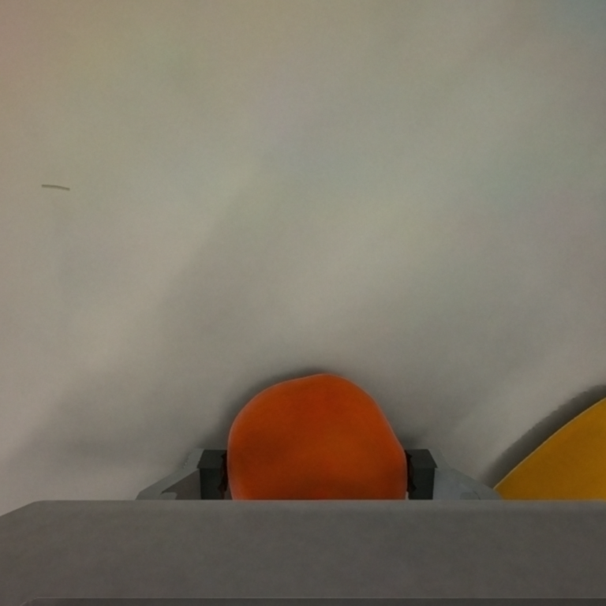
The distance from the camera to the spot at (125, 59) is 17.2cm.
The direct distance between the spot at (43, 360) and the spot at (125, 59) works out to 13.2cm.
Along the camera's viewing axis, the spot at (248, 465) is 16.5cm out.
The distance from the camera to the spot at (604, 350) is 19.8cm.
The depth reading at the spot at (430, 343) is 19.7cm.
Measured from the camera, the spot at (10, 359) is 19.7cm away.
